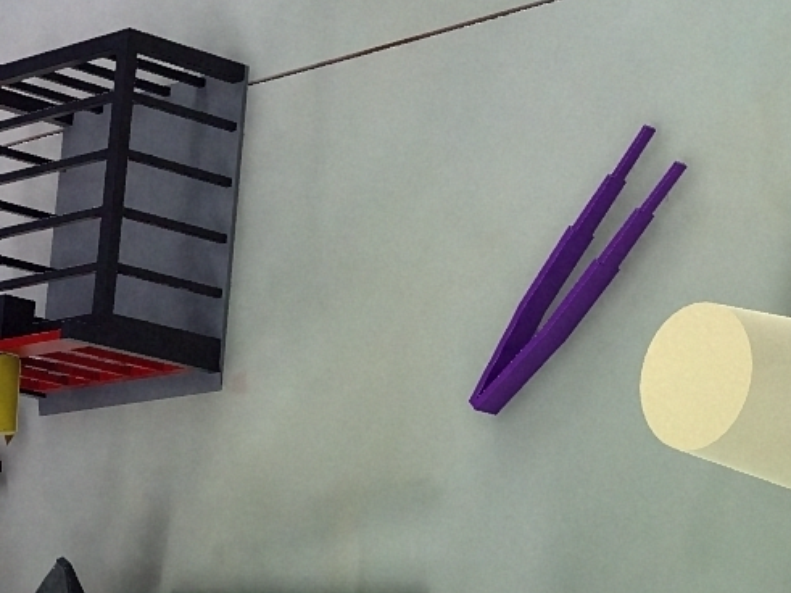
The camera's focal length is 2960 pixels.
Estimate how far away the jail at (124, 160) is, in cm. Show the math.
Actual size: about 17.8 cm
Endpoints: (124, 29), (124, 404)
Size in pixels = 404 - 29 = 375 px
Depth = focal length * actual size / size in pixels = 2960 * 17.8 / 375 = 140.5 cm
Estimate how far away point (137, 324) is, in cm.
127.8
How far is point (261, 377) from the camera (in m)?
1.289
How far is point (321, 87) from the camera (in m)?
1.298
